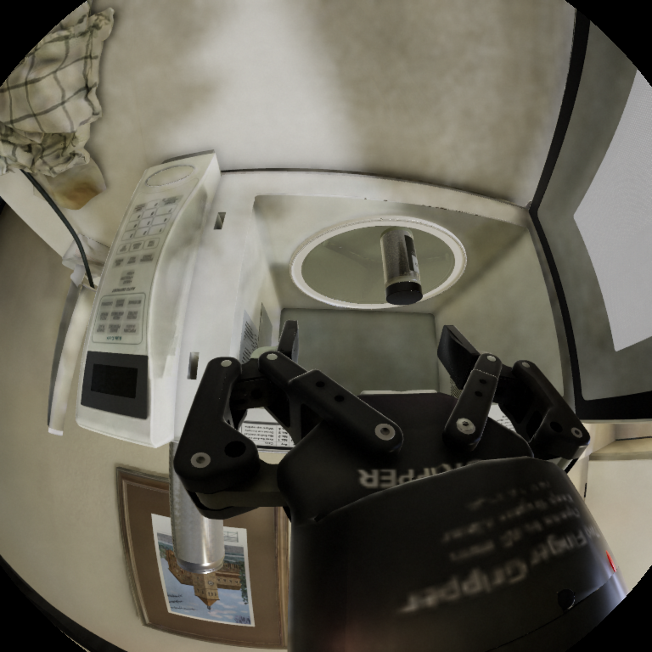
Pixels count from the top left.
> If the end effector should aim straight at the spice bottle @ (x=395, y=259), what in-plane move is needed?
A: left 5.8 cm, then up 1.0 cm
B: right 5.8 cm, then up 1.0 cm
B
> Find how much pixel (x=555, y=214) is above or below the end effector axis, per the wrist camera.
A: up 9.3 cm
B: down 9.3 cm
A
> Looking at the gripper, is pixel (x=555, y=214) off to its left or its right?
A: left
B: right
B
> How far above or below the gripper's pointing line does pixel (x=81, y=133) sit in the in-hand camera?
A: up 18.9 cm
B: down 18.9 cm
A
